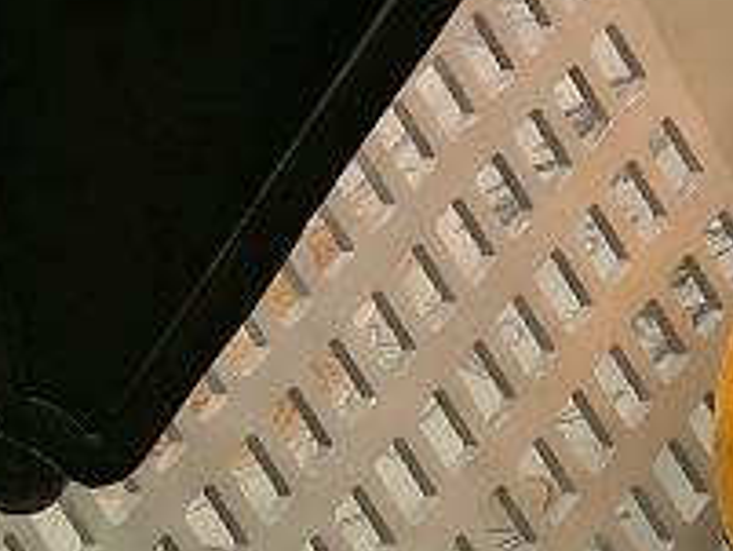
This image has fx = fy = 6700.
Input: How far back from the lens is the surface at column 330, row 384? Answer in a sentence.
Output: In this image, the depth of the surface at column 330, row 384 is roughly 934 mm.
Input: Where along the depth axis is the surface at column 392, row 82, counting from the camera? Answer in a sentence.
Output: From where the picture was taken, the surface at column 392, row 82 is about 482 mm away.
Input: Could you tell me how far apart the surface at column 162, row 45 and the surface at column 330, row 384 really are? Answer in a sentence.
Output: Measured point to point, the surface at column 162, row 45 and the surface at column 330, row 384 are 447 mm apart.
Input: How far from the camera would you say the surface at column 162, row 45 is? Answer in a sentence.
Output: The image puts the surface at column 162, row 45 at a depth of 488 mm.
